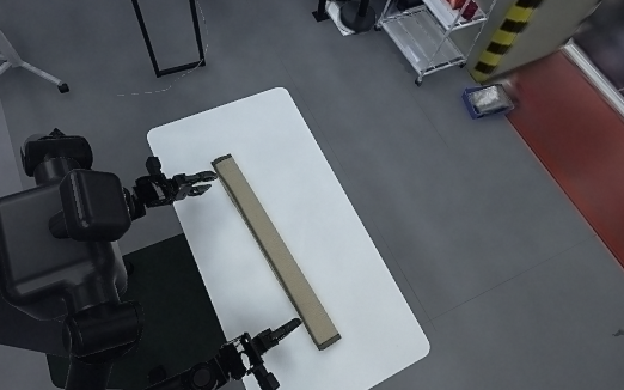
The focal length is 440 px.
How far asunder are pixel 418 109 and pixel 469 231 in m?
0.870

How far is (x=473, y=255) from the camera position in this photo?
2490 millimetres

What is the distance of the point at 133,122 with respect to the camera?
8.649 ft

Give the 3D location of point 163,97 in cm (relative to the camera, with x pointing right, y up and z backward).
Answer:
(-92.5, 60.7, -273.1)

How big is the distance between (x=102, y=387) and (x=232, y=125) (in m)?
1.060

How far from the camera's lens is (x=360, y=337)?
1.476 meters

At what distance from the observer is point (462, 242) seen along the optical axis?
2517mm

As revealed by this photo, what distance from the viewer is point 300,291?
150.6 centimetres

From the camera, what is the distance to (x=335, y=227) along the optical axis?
162.7 centimetres

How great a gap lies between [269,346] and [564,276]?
197.2 centimetres

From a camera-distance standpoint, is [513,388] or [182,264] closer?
[182,264]

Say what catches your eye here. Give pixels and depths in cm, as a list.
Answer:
- long brown strip [312, 321]: 147.0 cm
- rack [456, 20]: 248.9 cm

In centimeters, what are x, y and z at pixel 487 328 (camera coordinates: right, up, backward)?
(91.9, -69.8, -232.5)

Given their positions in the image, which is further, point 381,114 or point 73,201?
point 381,114

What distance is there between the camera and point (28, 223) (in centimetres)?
93.9

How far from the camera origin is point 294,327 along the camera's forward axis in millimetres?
1336

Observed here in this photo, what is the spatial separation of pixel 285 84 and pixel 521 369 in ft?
6.960

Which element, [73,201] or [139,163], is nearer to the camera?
[73,201]
